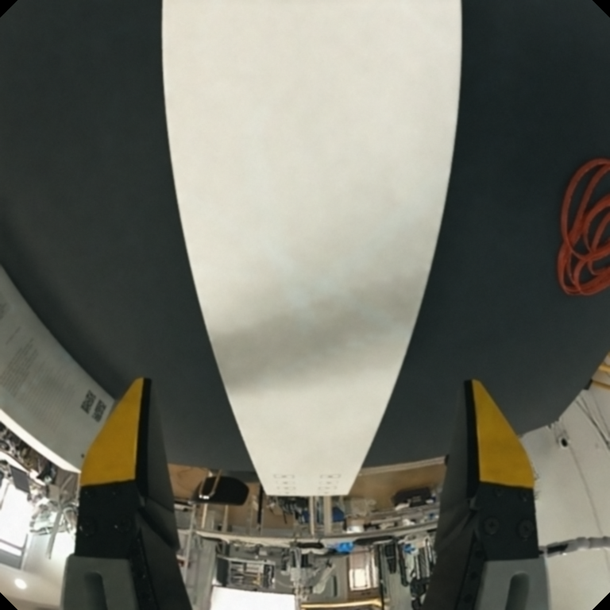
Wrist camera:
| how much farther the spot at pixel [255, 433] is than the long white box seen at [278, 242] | 5.3 centimetres |
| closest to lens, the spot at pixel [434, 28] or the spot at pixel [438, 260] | The spot at pixel [434, 28] |
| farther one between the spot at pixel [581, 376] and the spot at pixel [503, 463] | The spot at pixel [581, 376] |
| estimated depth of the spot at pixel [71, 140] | 13.0 centimetres |
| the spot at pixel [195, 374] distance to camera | 26.7 centimetres |
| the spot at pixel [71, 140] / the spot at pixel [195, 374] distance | 23.4 centimetres |
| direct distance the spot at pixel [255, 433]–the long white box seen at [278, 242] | 8.9 centimetres |
